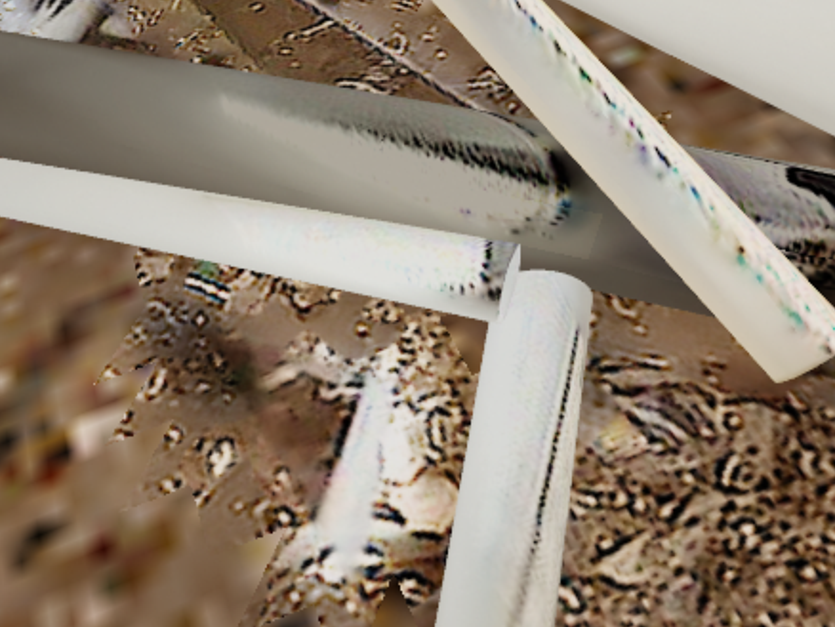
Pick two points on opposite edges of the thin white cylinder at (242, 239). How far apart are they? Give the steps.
Actual size ≈ 2.2 cm
Edge pixels: (238, 268), (250, 200)
Apparent size = √((250 − 238)² + (268 − 200)²) = 69 px
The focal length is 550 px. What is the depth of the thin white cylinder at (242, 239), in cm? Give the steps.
Distance = focal length × actual size / apparent size = 550 × 2.2 / 69 = 17.5 cm
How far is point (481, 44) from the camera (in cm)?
15.8
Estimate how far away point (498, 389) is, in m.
0.160
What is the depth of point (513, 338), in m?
0.163
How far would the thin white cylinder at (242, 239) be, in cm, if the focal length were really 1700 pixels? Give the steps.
Distance = focal length × actual size / apparent size = 1700 × 2.2 / 69 = 54.2 cm
